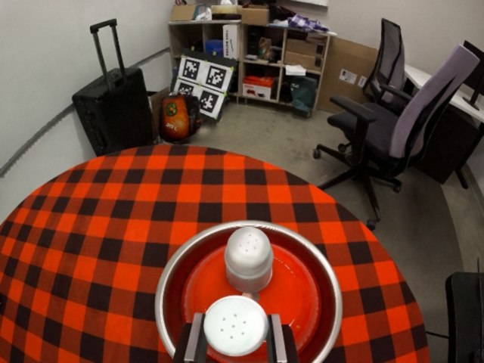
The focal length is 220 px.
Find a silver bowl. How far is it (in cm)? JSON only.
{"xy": [328, 295], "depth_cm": 21.2}
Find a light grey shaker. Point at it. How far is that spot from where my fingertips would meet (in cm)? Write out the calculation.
Where the fingertips would meet: pixel (236, 321), depth ≈ 11.8 cm
Light grey shaker: pixel (253, 246), depth ≈ 13.9 cm
Forward = object depth − fingertip depth = 13.9 − 11.8 = 2.1 cm
Right of the fingertips ≈ 1.1 cm
Down from the fingertips ≈ -4.3 cm
Straight-line distance = √(forward² + right² + down²) = √(2.1² + 1.1² + (-4.3)²) = 4.9 cm
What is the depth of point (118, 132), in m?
1.198
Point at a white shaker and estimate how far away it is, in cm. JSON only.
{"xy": [222, 324], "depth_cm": 8.8}
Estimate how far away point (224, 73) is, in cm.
167.5
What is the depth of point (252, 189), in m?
0.399
